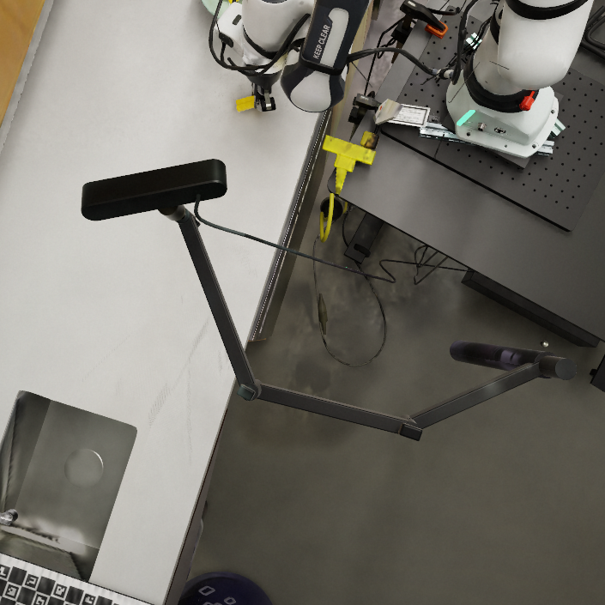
Q: Depth to point (33, 440), please. Answer in centimeters. Digits only.
A: 124.0
Q: between point (257, 479) and point (19, 343) which is further from camera
A: point (257, 479)
Q: Quick one: depth of point (46, 254) (centimeters)? Digits only.
A: 112.8
Q: How far into the scene is point (319, 360), counting from the camera (centimeters)? Digits only.
A: 197.6
